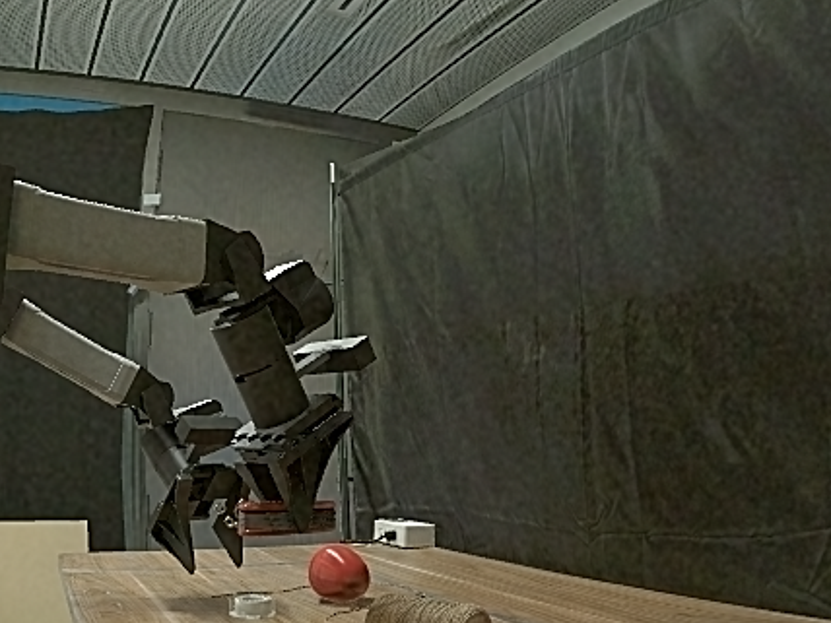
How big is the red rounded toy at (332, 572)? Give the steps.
Real size ≈ 7.8 cm
Edge pixels: (309, 572), (368, 572)
Apparent size = 368 - 309 = 59 px
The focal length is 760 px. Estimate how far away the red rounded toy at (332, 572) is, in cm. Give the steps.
Depth = focal length * real size / apparent size = 760 * 7.8 / 59 = 100.5 cm
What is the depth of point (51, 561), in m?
2.288
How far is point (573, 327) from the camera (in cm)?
114.9
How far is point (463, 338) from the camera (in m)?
1.405
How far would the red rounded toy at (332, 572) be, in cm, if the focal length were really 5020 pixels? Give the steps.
Depth = focal length * real size / apparent size = 5020 * 7.8 / 59 = 663.7 cm
